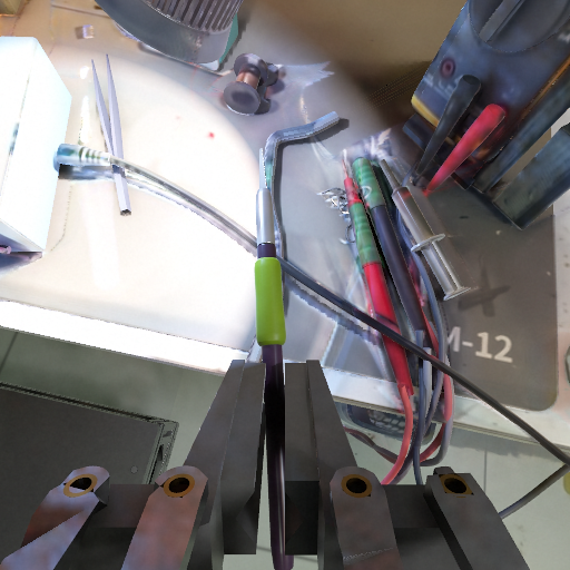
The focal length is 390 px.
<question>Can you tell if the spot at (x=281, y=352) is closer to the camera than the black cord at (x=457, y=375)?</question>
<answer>yes</answer>
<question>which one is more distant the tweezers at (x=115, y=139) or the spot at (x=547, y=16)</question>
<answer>the tweezers at (x=115, y=139)</answer>
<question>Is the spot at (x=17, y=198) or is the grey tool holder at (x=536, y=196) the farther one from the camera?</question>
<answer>the grey tool holder at (x=536, y=196)</answer>
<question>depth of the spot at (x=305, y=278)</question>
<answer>roughly 211mm</answer>
